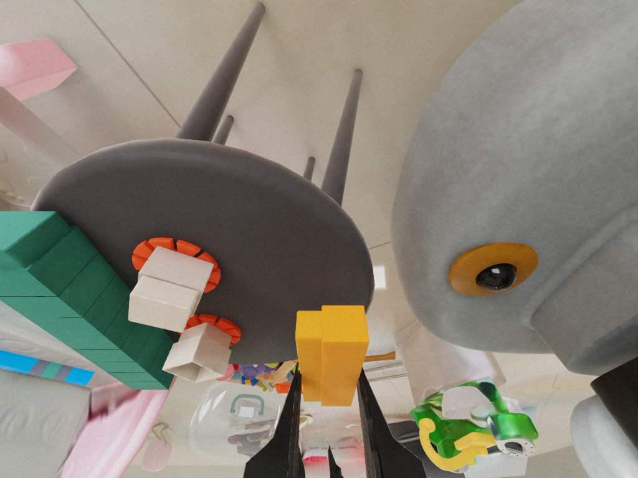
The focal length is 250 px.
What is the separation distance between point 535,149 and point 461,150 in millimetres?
61

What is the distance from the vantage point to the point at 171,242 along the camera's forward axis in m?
0.092

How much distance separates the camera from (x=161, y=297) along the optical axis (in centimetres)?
8.2

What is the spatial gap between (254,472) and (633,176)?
34.0cm

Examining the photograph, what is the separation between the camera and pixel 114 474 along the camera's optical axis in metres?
0.314

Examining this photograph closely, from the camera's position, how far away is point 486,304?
0.344 m

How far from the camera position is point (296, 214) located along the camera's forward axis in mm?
85

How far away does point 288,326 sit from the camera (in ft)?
0.445

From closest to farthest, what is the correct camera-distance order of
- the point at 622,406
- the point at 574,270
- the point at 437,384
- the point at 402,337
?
the point at 622,406 → the point at 574,270 → the point at 437,384 → the point at 402,337

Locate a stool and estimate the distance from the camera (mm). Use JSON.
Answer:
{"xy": [264, 250], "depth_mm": 97}

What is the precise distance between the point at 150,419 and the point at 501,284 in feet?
1.608

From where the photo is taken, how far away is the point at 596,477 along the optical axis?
241mm

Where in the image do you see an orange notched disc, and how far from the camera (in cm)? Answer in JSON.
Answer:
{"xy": [146, 249], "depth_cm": 9.3}

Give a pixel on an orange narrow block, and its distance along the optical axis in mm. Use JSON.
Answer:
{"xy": [339, 346], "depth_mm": 76}

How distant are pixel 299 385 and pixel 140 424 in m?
0.396

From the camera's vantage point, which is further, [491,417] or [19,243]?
[491,417]

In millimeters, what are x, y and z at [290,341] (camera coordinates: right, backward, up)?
(-17, -147, -60)

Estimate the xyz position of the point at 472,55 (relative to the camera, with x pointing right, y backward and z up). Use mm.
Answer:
(180, -294, 216)

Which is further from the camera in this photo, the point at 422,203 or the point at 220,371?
the point at 422,203

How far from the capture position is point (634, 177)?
0.700 feet
